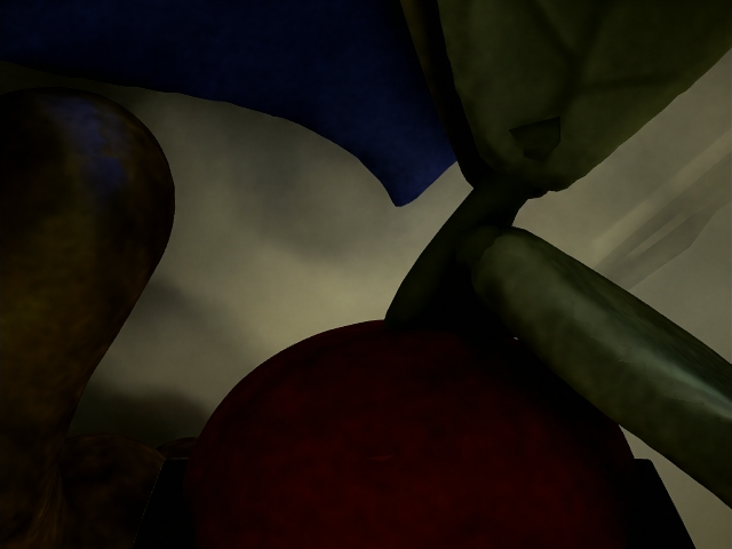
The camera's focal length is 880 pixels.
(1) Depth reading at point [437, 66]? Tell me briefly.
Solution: About 13.4cm from the camera.
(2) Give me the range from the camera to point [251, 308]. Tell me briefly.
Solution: 20.7cm or so.
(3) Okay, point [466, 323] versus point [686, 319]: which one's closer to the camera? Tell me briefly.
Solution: Point [466, 323] sits closer.
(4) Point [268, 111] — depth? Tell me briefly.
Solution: Roughly 15.2cm.
